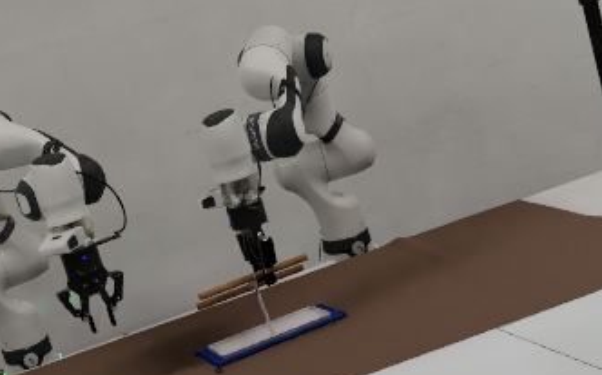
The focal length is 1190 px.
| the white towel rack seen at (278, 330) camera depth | 8.0 feet |
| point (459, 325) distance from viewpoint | 7.2 feet |
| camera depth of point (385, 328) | 7.5 feet |
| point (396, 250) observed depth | 9.3 feet |
